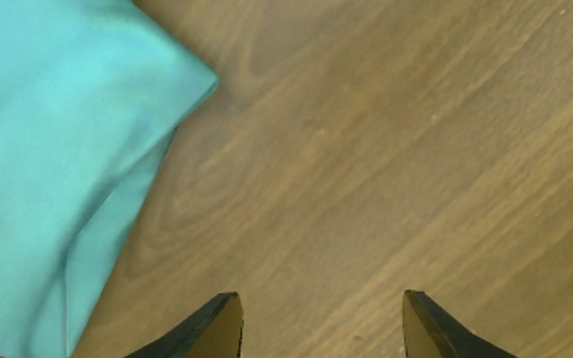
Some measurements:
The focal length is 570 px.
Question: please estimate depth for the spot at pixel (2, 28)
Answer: The range from the camera to the spot at pixel (2, 28) is 8.1 inches.

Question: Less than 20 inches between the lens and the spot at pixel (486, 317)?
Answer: Yep.

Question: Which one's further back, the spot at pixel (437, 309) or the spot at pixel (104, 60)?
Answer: Given the spot at pixel (437, 309) and the spot at pixel (104, 60), the farther one from the lens is the spot at pixel (104, 60).

